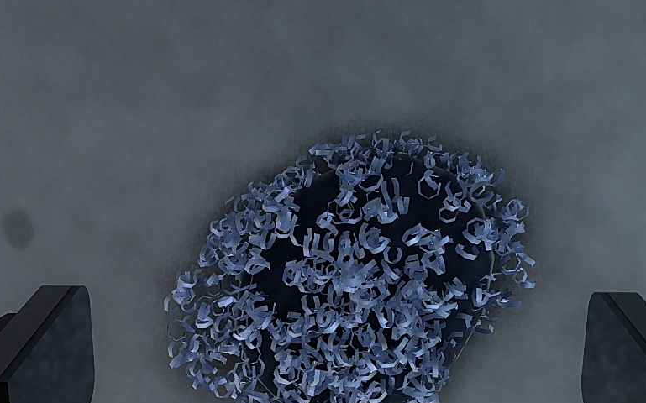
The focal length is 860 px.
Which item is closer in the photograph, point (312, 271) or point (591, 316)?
point (591, 316)

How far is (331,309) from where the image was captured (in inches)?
6.62

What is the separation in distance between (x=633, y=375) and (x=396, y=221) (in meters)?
0.06

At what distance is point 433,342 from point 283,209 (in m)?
0.04

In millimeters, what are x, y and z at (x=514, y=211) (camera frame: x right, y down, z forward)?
(39, 2, 176)

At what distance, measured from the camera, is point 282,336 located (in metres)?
0.17

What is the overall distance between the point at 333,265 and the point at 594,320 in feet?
0.17

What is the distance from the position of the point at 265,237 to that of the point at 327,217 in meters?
0.01

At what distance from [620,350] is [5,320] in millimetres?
97

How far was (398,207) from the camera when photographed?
6.61 inches

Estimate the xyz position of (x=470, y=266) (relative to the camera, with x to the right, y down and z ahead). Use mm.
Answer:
(30, 13, 175)

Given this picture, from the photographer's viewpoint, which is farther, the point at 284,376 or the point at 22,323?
the point at 284,376

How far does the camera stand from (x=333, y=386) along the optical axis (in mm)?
174

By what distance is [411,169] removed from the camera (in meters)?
0.17

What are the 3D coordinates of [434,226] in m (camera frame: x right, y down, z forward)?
(0.022, 0.005, 0.171)

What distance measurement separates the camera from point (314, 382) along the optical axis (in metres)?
0.17

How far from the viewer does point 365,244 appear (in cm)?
16.6

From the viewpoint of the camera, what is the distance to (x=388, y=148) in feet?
0.58

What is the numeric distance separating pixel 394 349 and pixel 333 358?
0.01 m

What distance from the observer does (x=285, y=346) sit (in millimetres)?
176

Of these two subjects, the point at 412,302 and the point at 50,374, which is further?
the point at 412,302
